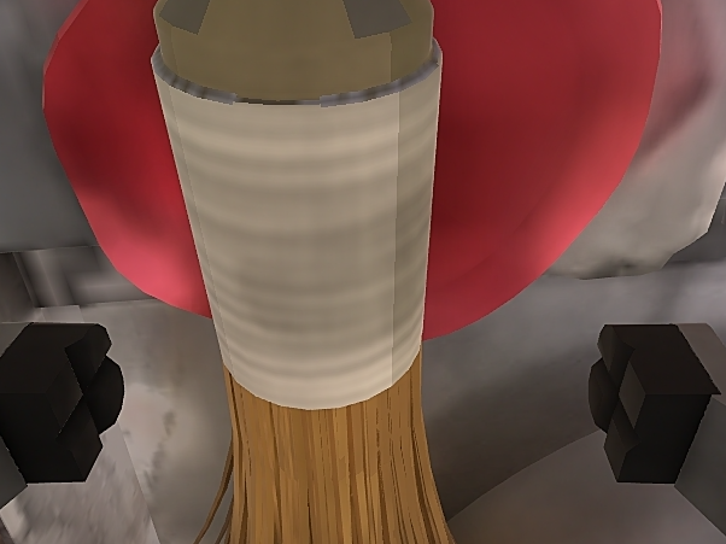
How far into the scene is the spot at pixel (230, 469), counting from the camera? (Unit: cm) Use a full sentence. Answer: The camera is separated from the spot at pixel (230, 469) by 20.3 cm.
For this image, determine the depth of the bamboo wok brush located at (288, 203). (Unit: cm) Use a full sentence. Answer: Along the camera's viewing axis, the bamboo wok brush located at (288, 203) is 9.7 cm out.
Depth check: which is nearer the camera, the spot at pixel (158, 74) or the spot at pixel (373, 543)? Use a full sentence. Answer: Depth-wise, of the spot at pixel (158, 74) and the spot at pixel (373, 543), the nearer is the spot at pixel (158, 74).
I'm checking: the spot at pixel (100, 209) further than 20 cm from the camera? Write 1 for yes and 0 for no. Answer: 0
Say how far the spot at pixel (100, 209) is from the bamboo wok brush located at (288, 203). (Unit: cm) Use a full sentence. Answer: Taking depth into account, the spot at pixel (100, 209) and the bamboo wok brush located at (288, 203) are 7.0 cm apart.
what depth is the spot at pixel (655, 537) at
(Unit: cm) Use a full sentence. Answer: The spot at pixel (655, 537) is at a depth of 23.0 cm.
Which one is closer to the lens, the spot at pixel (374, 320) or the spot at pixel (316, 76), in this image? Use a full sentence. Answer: Of the spot at pixel (374, 320) and the spot at pixel (316, 76), the lower depth value goes to the spot at pixel (316, 76).
